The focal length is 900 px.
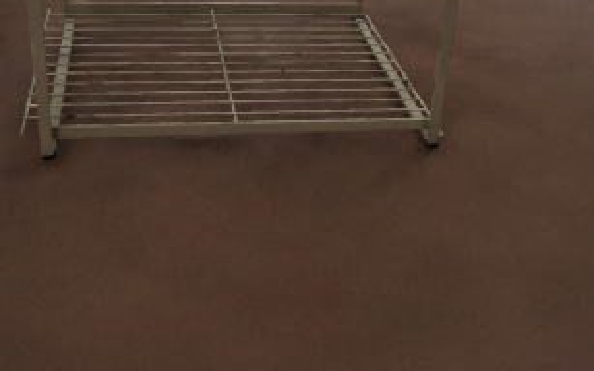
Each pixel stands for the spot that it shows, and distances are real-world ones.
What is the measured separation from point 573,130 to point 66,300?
0.43 meters

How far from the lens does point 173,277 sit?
1.774 ft

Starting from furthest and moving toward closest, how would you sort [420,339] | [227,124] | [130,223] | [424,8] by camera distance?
1. [424,8]
2. [227,124]
3. [130,223]
4. [420,339]

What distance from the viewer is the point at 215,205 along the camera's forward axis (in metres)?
0.61

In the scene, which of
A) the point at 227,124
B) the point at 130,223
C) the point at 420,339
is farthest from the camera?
the point at 227,124

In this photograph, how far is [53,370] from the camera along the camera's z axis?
1.541 ft

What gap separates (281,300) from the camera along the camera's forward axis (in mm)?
527

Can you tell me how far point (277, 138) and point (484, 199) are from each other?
16.9 cm

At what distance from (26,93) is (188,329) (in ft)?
1.08

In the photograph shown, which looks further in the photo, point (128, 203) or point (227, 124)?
point (227, 124)

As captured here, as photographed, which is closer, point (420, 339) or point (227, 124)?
point (420, 339)

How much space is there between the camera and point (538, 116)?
755 millimetres

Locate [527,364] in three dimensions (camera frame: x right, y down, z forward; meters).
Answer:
(0.125, 0.097, 0.488)

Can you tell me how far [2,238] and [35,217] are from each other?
2.9cm

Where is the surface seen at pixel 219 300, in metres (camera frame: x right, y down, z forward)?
(-0.044, 0.066, 0.524)

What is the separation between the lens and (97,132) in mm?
650

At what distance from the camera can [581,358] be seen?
49.3 centimetres

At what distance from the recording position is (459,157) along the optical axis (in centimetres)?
68.6

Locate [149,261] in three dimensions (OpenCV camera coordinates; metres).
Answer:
(-0.089, 0.046, 0.553)

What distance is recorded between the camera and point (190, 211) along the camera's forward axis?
60.4 cm

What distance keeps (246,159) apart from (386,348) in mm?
222

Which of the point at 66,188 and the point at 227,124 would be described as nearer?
the point at 66,188

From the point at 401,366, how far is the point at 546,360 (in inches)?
3.19
